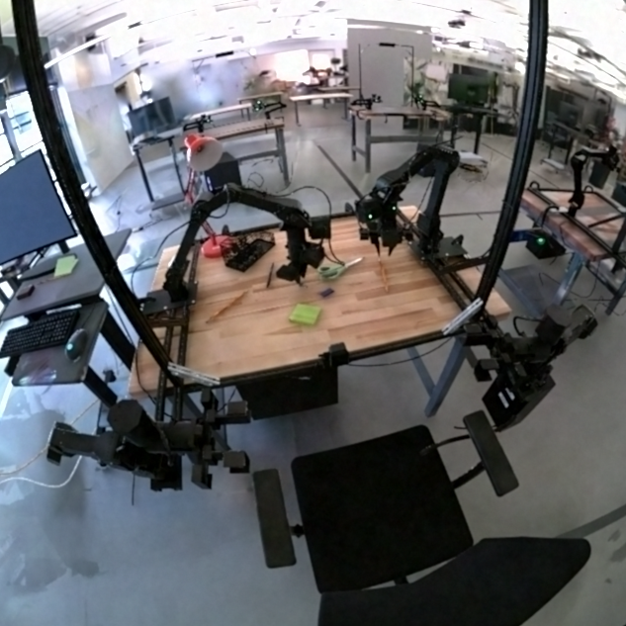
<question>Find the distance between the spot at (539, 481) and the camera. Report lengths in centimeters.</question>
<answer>112.4 cm.</answer>
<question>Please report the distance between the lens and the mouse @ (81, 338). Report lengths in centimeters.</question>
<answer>78.1 cm.</answer>
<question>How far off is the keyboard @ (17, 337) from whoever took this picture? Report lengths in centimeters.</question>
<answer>80.4 cm.</answer>
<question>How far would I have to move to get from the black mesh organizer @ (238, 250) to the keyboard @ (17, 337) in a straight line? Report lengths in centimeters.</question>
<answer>97.1 cm.</answer>
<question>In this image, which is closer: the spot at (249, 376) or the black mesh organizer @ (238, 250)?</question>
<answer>The spot at (249, 376).</answer>
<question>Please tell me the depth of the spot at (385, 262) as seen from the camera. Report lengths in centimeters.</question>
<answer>109.2 cm.</answer>
